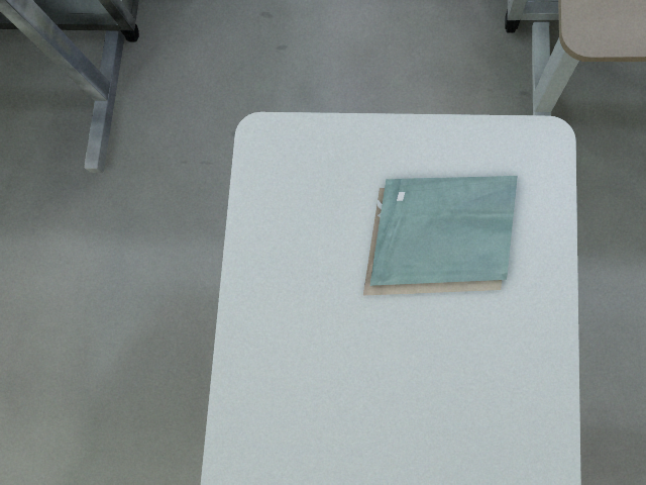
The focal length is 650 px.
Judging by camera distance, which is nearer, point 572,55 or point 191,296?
point 572,55

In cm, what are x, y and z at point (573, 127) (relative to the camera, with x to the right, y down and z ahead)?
(78.0, -35.6, 200.9)

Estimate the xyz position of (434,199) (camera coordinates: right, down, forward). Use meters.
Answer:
(0.188, -0.072, 1.090)

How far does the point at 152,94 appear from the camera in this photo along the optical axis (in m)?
2.207

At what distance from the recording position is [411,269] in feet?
3.512

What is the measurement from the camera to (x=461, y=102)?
2.070 m

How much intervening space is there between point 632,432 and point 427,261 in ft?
3.691

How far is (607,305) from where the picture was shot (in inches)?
74.18

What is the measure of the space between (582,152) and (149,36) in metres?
1.496

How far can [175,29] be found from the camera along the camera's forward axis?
225.1 centimetres

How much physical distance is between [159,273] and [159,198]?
249mm

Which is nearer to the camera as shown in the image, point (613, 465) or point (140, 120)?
point (613, 465)

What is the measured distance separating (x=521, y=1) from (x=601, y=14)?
0.861m

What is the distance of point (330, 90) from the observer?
213.3cm

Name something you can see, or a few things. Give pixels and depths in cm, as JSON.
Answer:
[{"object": "beige rectangular sheet", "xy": [432, 287], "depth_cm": 106.8}, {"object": "teal cloth", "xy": [433, 210], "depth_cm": 108.6}]

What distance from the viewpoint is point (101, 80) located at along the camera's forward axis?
6.939 ft

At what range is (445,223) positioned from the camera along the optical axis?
3.541 feet

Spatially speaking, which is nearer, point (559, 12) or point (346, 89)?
point (559, 12)
